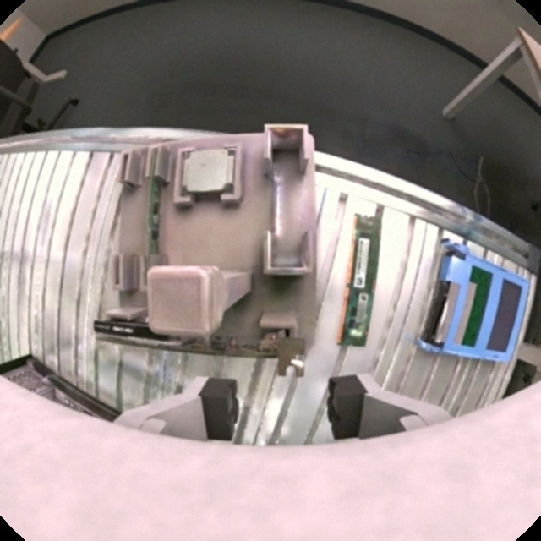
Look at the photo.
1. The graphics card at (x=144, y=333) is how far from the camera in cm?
16.1 centimeters
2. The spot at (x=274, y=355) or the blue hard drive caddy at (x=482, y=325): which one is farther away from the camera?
The blue hard drive caddy at (x=482, y=325)
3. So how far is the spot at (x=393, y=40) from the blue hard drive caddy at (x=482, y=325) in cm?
184.2 centimeters
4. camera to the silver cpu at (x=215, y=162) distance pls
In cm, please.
21.8 centimeters
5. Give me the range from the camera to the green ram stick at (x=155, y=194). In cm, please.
21.8 centimeters
